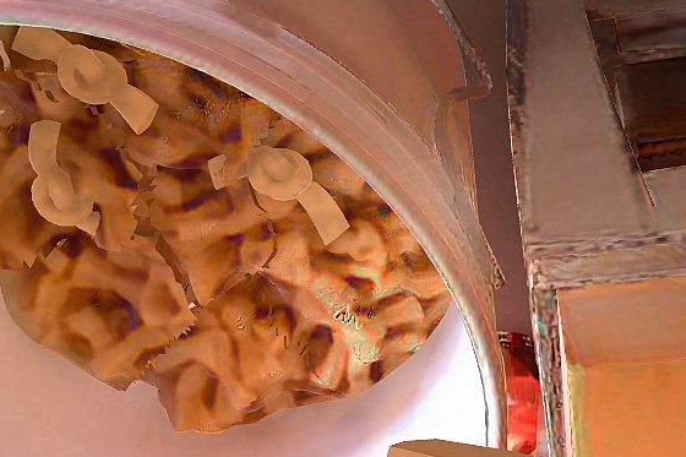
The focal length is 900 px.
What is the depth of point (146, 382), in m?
0.532
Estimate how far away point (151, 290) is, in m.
0.479
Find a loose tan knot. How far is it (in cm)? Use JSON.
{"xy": [47, 197], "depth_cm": 43.4}
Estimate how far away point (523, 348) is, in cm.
68.9
